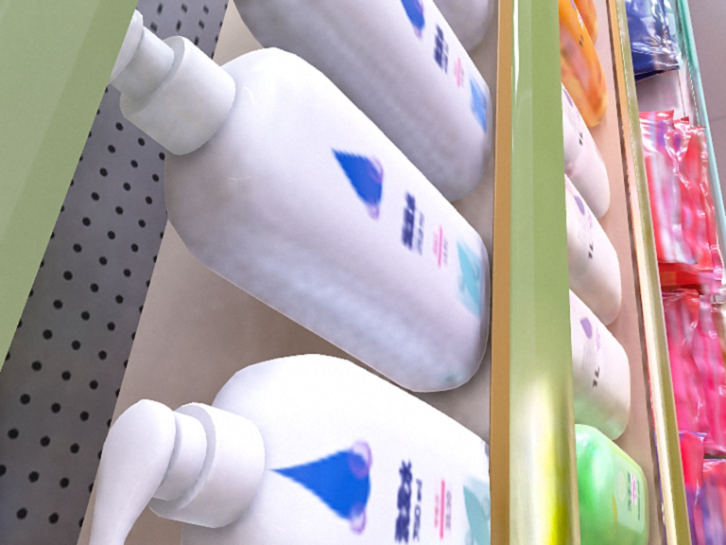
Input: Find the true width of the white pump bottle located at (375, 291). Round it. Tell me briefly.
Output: About 0.09m.
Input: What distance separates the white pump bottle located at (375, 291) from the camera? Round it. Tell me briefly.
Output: Roughly 0.26m.
